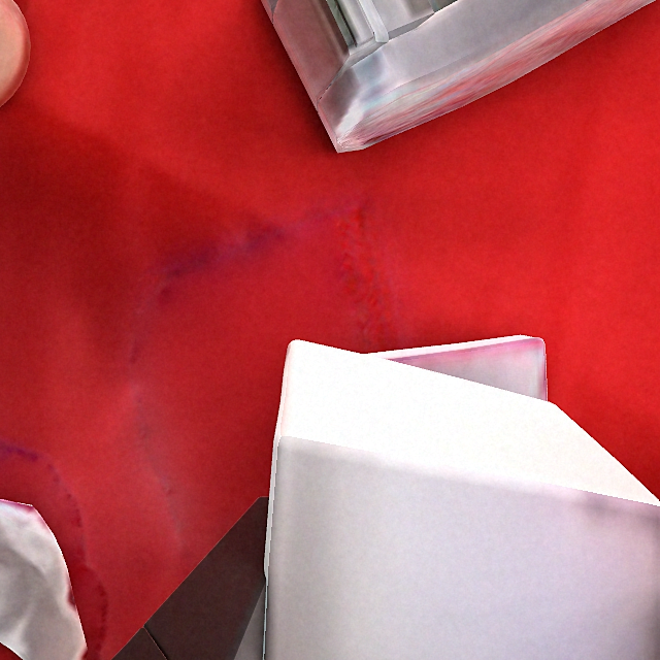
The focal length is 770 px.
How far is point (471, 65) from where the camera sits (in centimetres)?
16.3

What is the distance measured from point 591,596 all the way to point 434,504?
22mm

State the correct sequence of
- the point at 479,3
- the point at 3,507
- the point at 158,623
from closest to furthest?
the point at 158,623 → the point at 479,3 → the point at 3,507

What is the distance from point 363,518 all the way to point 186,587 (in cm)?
2.1

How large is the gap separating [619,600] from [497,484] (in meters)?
0.020

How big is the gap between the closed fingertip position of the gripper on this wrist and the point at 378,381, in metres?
0.023

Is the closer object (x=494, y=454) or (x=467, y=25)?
(x=494, y=454)

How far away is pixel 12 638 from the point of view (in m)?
0.197

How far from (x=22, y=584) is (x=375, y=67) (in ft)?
0.504

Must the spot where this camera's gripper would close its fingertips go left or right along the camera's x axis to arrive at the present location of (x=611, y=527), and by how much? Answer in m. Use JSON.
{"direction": "right", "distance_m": 0.018}

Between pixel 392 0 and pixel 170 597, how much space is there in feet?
0.428

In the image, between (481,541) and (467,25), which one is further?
(467,25)

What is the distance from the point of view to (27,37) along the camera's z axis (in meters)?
0.193

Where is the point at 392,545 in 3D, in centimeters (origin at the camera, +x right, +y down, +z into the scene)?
(0.7, 2.5, 8.9)

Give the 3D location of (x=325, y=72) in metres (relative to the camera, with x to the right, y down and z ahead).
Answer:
(-0.001, -0.057, 0.171)

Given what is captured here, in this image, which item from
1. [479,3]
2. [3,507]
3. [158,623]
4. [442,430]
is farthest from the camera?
[3,507]

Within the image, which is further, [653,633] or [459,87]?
[459,87]

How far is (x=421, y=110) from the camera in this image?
18.0cm

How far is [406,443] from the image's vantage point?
9.2cm

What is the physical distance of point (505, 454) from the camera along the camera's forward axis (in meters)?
0.096

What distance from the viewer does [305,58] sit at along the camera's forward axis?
177 mm

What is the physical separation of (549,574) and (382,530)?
0.066 feet

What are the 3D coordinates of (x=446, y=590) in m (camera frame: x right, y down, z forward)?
(0.013, 0.030, 0.089)

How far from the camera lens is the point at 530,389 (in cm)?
15.2

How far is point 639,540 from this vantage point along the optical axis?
9.0 centimetres

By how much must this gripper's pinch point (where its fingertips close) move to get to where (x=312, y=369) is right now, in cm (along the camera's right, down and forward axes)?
(-1.7, -2.3, 0.4)

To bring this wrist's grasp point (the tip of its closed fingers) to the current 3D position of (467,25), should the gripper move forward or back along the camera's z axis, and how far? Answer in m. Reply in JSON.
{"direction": "forward", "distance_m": 0.046}
